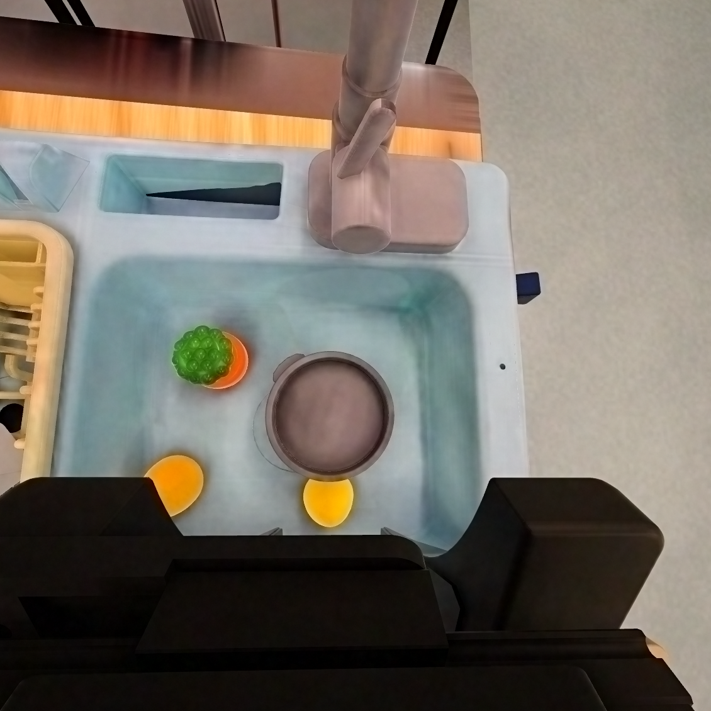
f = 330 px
The yellow dish rack at (5, 279) — how much sideways and how much up or down to line up? Answer in centimetres. Round it. Write numbers in words. -> Left seventeen centimetres, up eleven centimetres.
how far ahead of the gripper tips is the yellow dish rack at (5, 279) along its axis
Answer in centimetres. Round it. Write numbers in words. -> Seven centimetres.
What is the remaining forward travel for the fingers to reach the carrot? Answer in centimetres. Round it. Write numbers in words. -> Six centimetres.
Say whether the carrot is left of the gripper. (Y/N) -> Y.
alignment move for the grey faucet knob? Answer in centimetres. Round it. Write numbers in words. -> Right one centimetre, up thirteen centimetres.
Based on this wrist cam shot, is the spot at (280, 245) left of where the TCP is now? (Y/N) -> Y.
How far ahead of the fingertips is the grey faucet knob, measured along the gripper's pointing direction? Answer in centimetres. Round it. Write numbers in words. -> Three centimetres.
